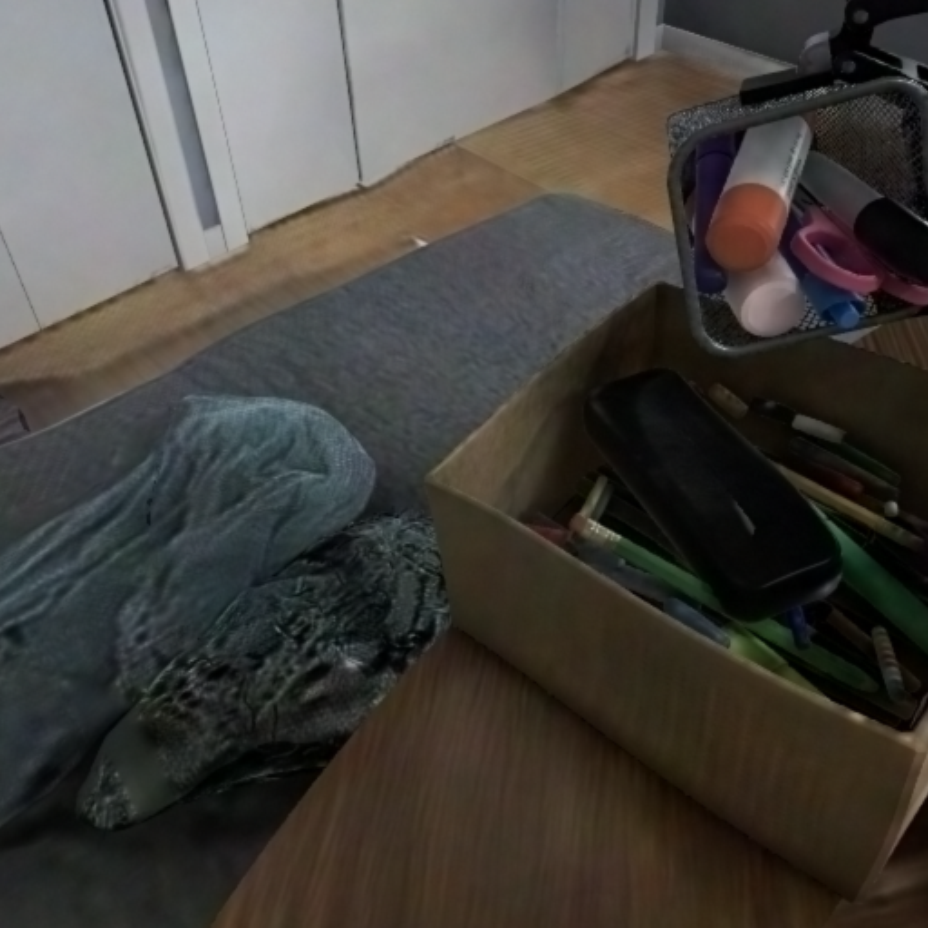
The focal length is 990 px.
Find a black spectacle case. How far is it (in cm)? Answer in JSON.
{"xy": [771, 544], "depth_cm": 42.9}
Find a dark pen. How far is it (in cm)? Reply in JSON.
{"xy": [881, 492], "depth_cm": 49.4}
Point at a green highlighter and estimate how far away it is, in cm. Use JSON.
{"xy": [894, 609], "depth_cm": 45.2}
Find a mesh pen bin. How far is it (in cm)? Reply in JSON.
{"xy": [682, 145], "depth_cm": 38.0}
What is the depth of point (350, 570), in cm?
103.8
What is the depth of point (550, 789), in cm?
44.7
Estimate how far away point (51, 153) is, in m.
2.09
